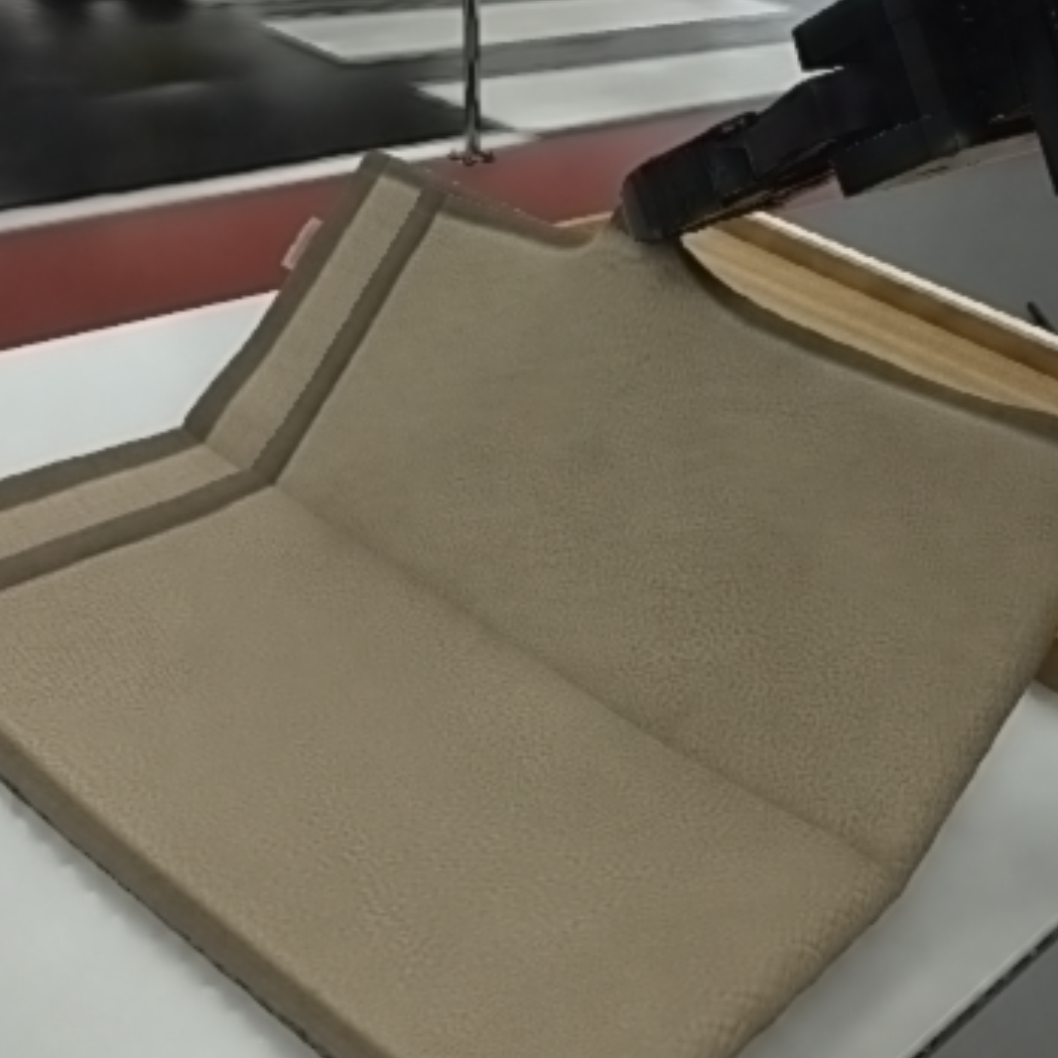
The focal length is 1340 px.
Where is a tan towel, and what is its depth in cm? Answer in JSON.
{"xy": [569, 841], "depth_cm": 44.2}
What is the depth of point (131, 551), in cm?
54.5
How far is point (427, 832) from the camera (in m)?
0.441
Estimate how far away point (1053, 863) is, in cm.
47.1
